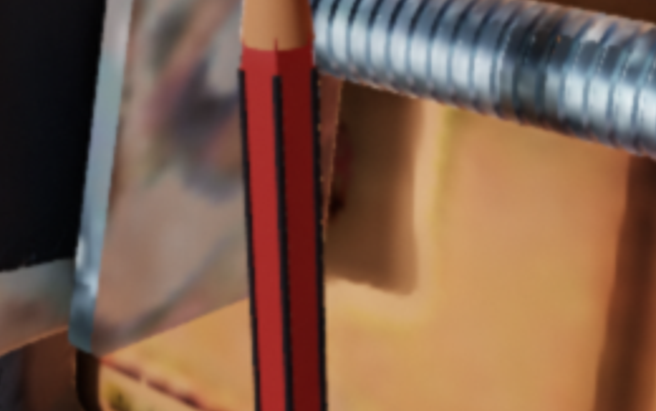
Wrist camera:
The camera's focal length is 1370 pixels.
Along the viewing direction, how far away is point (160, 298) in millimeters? around 156 mm
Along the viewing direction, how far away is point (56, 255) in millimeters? around 153 mm
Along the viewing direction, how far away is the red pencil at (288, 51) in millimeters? around 110 mm
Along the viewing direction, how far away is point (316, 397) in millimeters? around 123 mm
